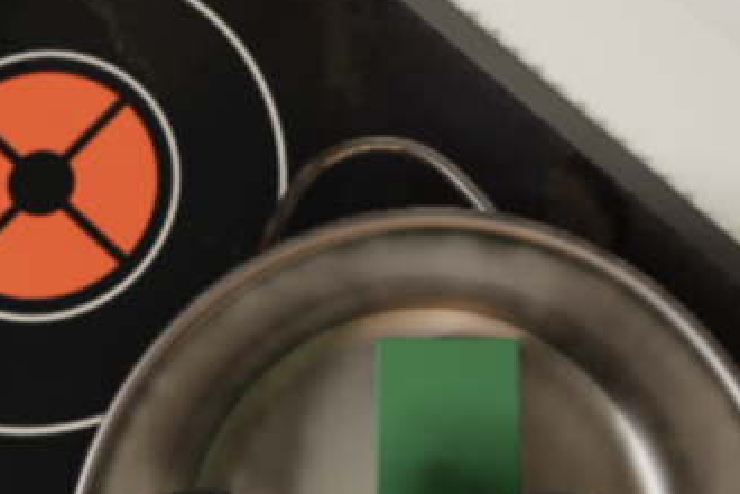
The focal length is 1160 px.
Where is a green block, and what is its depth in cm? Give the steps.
Pixel: (424, 414)
Endpoints: (377, 450), (521, 450)
Size in the image = 521 - 377 = 144 px
Physical size ≈ 2.5 cm
Distance = focal length * physical size / size in the image = 1160 * 2.5 / 144 = 20.1 cm
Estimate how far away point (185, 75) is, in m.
0.260
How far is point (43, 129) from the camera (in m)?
0.257
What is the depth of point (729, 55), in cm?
26.5
